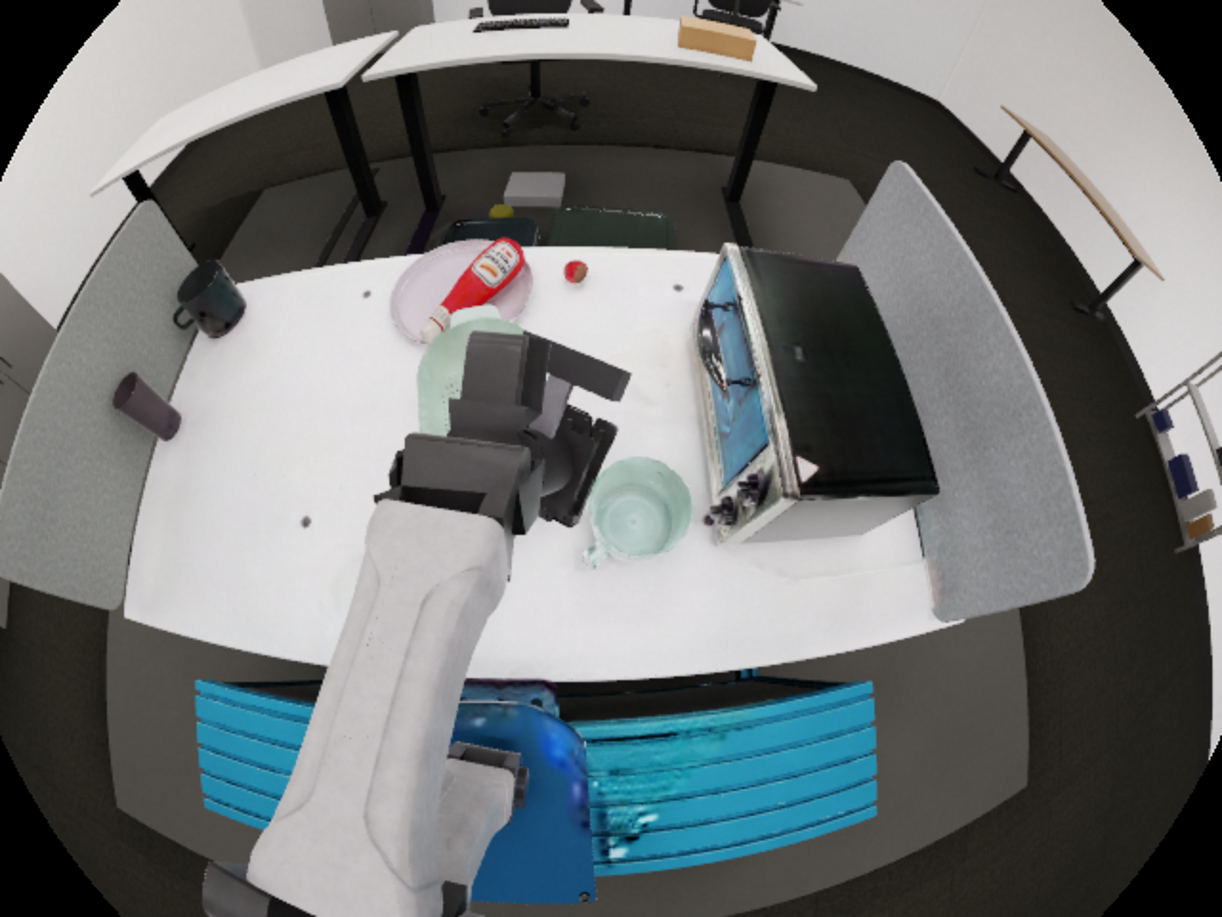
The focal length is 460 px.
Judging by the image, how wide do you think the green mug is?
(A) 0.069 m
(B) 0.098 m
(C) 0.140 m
(C)
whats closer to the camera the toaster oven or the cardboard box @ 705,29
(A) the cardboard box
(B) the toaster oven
(B)
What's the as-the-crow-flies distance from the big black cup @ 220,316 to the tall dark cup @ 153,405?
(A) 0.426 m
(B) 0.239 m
(B)
